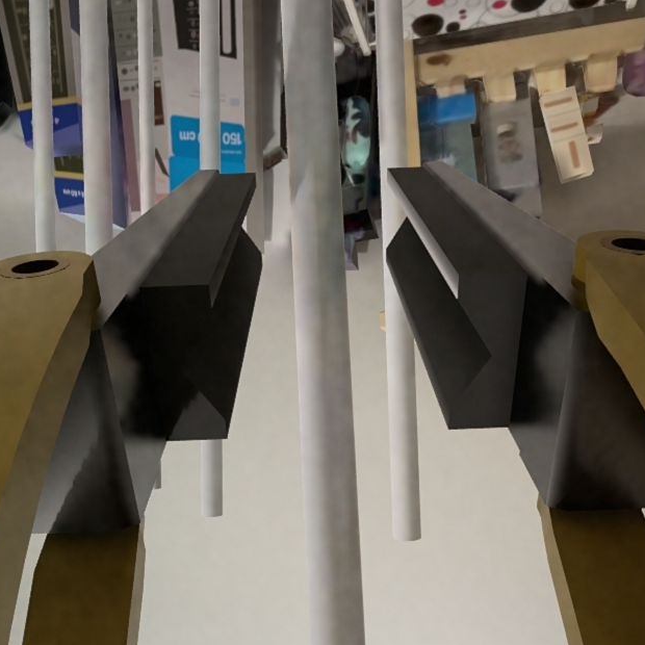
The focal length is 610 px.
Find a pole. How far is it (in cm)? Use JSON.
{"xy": [310, 46], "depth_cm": 13.5}
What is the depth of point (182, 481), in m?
1.557
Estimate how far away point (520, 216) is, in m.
0.085
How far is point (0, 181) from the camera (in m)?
1.764
